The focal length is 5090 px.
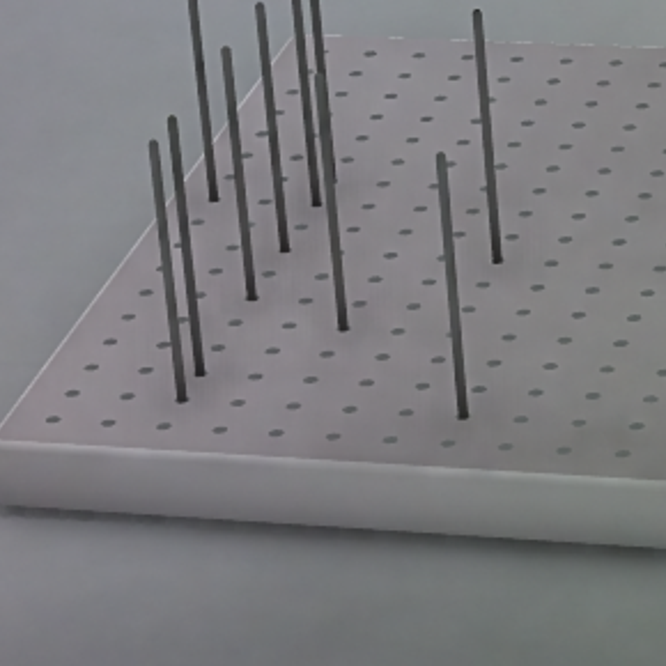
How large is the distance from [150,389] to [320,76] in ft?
0.20

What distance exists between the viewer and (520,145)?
0.93 metres

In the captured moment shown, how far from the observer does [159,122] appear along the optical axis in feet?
3.24

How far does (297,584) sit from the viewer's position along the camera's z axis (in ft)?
2.66

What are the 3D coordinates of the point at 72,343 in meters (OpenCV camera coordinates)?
(-0.045, 0.002, 0.871)

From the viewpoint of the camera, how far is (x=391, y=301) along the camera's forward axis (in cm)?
87.5

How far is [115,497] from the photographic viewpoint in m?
0.84

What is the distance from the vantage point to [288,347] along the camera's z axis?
0.86 meters

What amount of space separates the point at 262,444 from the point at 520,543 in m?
0.05

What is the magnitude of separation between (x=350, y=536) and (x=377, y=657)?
0.136 ft

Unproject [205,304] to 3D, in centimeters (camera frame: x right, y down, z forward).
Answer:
(-2.2, -0.5, 88.0)

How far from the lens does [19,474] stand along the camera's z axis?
84.0cm

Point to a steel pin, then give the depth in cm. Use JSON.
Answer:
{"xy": [453, 334], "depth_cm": 82.5}

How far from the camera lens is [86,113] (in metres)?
1.00
